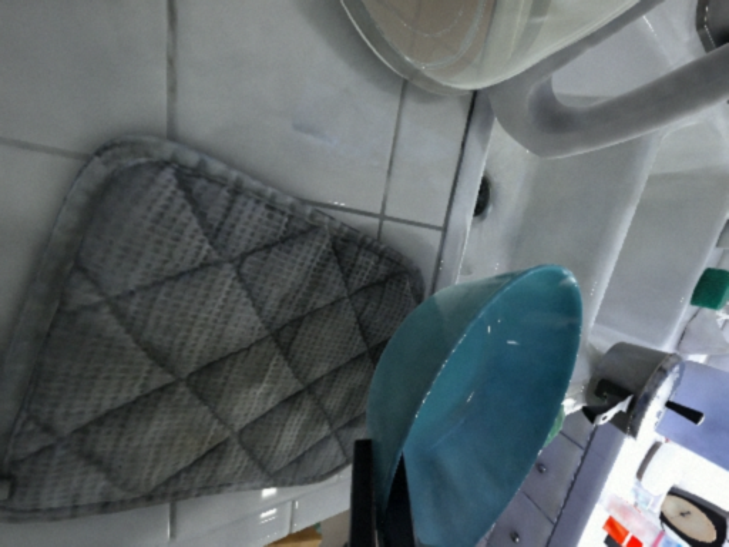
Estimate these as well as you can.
Comparing how far the spot at (677, 476) and the blue bowl at (467, 420) are from the camera, the nearer is the blue bowl at (467, 420).
The 3D distance between the blue bowl at (467, 420) and the spot at (689, 261) comes to 81 centimetres.
Going straight from the spot at (106, 89) to the spot at (677, 476) covers 162 centimetres.
Of the spot at (667, 183) and the spot at (171, 469), the one with the larger depth is the spot at (667, 183).
Measured from the camera, the farther of the spot at (252, 332) and the spot at (689, 261) is the spot at (689, 261).
